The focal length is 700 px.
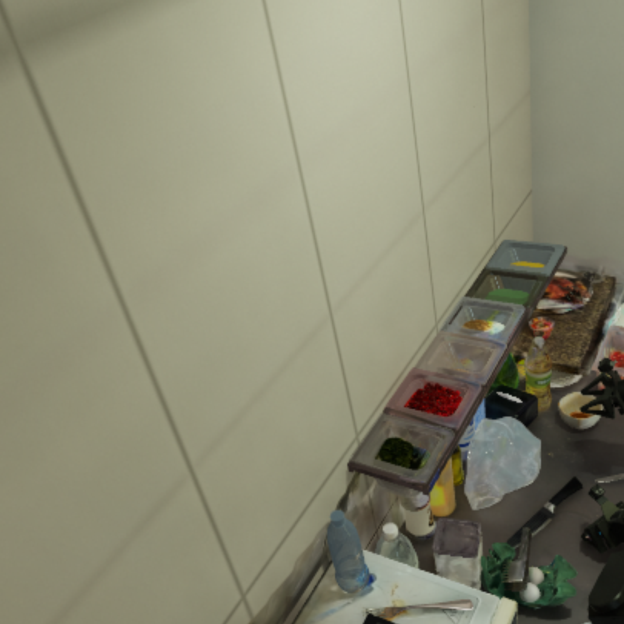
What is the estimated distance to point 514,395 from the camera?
2.097 meters

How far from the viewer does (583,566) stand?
1.693m

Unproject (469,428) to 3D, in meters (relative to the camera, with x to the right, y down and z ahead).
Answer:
(0.442, 0.326, 1.974)

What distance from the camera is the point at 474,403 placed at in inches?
65.08

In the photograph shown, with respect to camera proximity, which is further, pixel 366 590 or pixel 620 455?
pixel 620 455

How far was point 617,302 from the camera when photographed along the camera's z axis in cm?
229.6

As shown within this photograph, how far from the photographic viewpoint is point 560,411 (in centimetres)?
205.5

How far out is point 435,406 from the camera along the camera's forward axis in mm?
1687

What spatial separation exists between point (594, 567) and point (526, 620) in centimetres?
22.1

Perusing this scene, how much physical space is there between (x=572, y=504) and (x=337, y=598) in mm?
774

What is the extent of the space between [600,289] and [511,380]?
49.9 cm

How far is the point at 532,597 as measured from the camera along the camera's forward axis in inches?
62.71

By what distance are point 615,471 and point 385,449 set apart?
72.2 cm

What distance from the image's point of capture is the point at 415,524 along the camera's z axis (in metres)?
1.807

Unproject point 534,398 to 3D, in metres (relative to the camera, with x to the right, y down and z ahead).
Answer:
(0.652, 0.256, 2.072)

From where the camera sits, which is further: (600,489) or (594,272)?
(594,272)

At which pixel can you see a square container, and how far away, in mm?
(460, 532), 1682 mm

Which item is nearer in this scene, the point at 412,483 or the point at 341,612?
the point at 341,612
